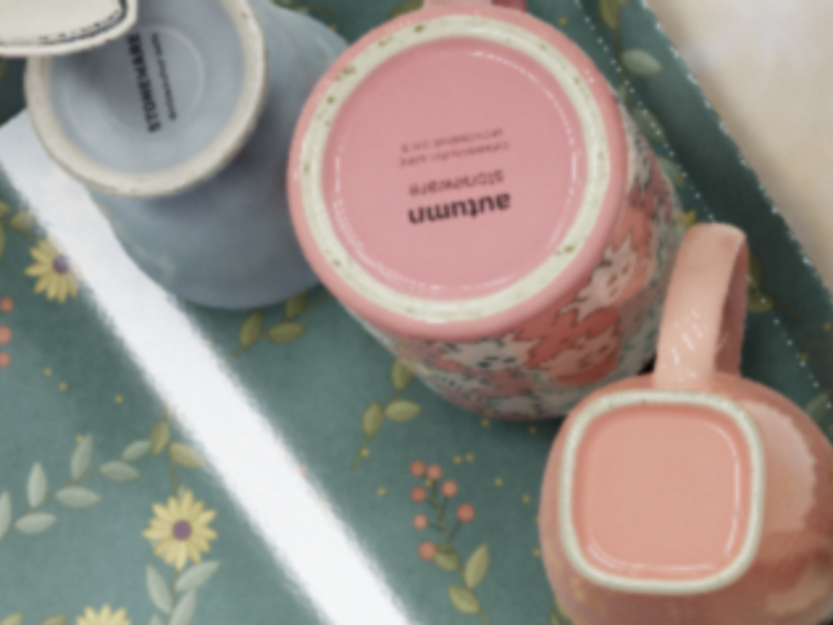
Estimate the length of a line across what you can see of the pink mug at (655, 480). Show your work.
Actual span ≈ 7.6 cm
Endpoints: (539, 531), (808, 415)
Apparent span = √((808 - 539)² + (531 - 415)²) = 293 px
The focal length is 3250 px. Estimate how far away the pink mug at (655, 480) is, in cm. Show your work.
Distance = focal length · actual span / apparent span = 3250 · 7.6 / 293 = 84.3 cm
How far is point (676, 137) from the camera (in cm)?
90.6
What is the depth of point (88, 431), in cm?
94.3
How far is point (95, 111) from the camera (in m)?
0.856
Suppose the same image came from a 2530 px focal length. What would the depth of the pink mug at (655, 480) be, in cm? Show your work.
Distance = focal length · actual span / apparent span = 2530 · 7.6 / 293 = 65.6 cm
